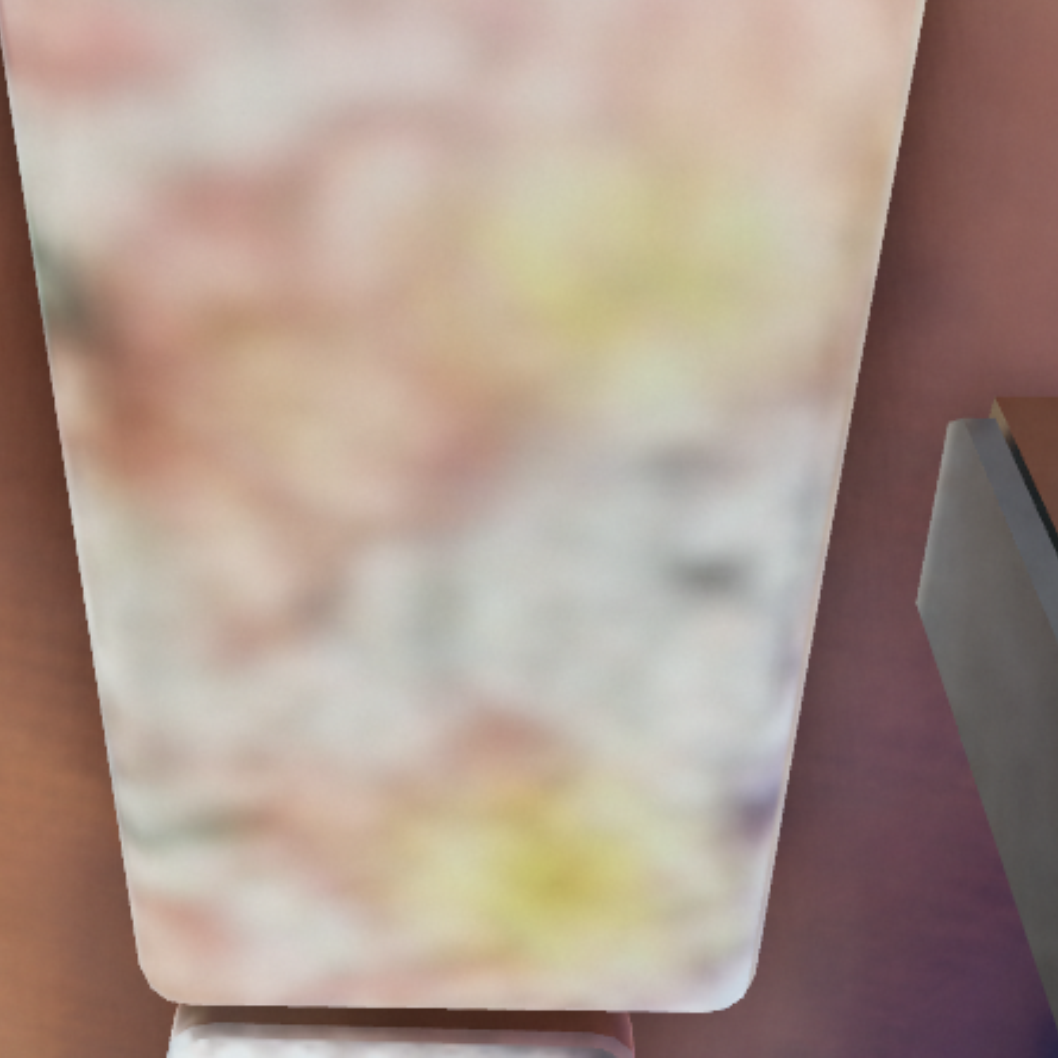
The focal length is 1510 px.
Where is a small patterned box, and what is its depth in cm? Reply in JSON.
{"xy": [462, 391], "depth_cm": 10.1}
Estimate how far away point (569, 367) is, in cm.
10.0
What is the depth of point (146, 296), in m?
0.097
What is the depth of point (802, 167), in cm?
9.3
